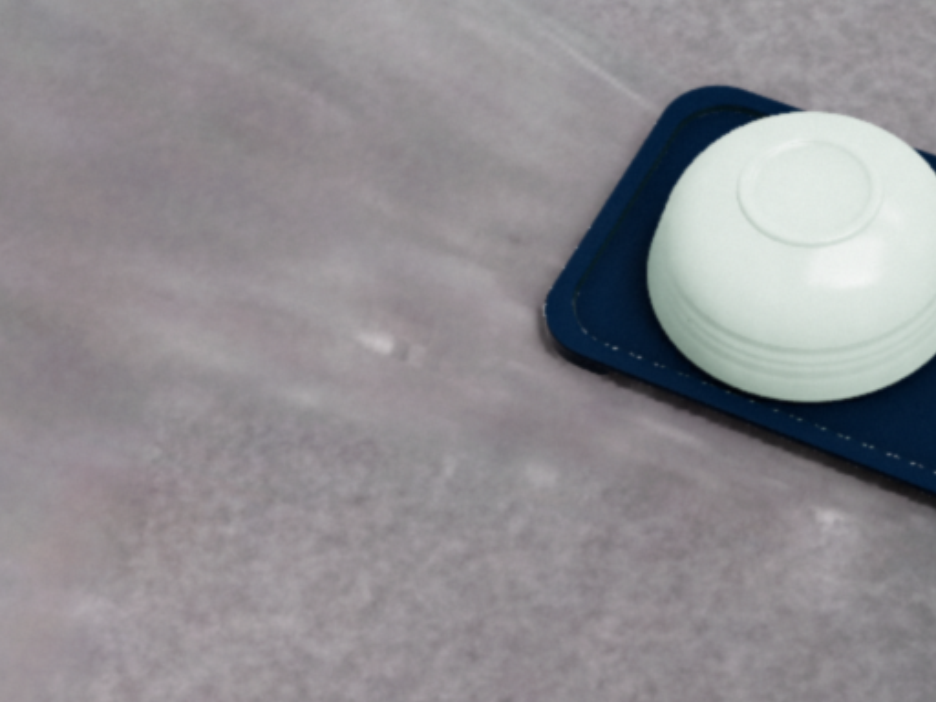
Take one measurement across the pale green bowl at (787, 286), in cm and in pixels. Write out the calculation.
Physical size ≈ 12.5 cm
Edges: (760, 394), (869, 122)
Apparent size = √((869 - 760)² + (394 - 122)²) = 293 px
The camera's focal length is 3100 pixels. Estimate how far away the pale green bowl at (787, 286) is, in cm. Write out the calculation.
Distance = focal length · physical size / apparent size = 3100 · 12.5 / 293 = 132.3 cm
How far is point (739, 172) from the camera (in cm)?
128.3
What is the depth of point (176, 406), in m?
1.307
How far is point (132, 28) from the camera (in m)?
1.430
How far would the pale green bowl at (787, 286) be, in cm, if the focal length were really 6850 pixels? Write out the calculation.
Distance = focal length · physical size / apparent size = 6850 · 12.5 / 293 = 292.2 cm
